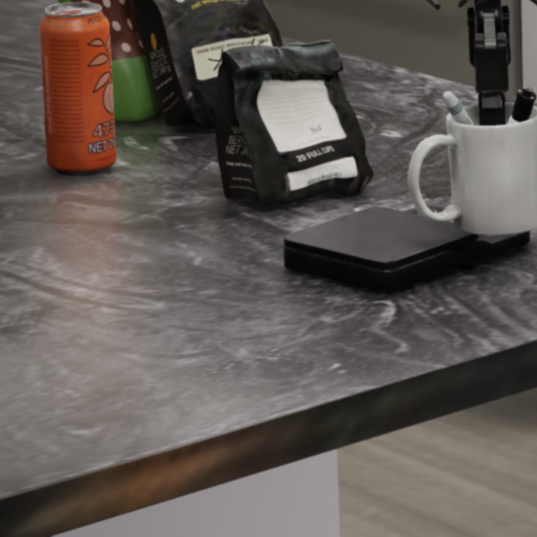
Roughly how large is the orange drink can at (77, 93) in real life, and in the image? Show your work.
Physical size ≈ 16.5 cm
Edges: (72, 2), (82, 176)
Size in pixels = sqrt((82 - 72)^2 + (176 - 2)^2) = 174 px
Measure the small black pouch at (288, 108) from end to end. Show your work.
Physical size ≈ 14.3 cm
Edges: (282, 46), (299, 201)
Size in pixels = sqrt((299 - 282)^2 + (201 - 46)^2) = 156 px
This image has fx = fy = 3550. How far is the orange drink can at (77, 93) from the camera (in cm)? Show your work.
Depth = focal length * physical size / size in pixels = 3550 * 16.5 / 174 = 336.6 cm
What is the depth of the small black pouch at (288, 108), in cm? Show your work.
Depth = focal length * physical size / size in pixels = 3550 * 14.3 / 156 = 325.4 cm
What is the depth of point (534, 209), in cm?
299.4
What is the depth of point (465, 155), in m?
2.975
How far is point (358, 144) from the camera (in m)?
3.282
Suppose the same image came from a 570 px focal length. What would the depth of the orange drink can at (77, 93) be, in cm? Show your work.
Depth = focal length * physical size / size in pixels = 570 * 16.5 / 174 = 54.1 cm
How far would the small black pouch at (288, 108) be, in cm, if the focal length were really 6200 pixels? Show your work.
Depth = focal length * physical size / size in pixels = 6200 * 14.3 / 156 = 568.3 cm
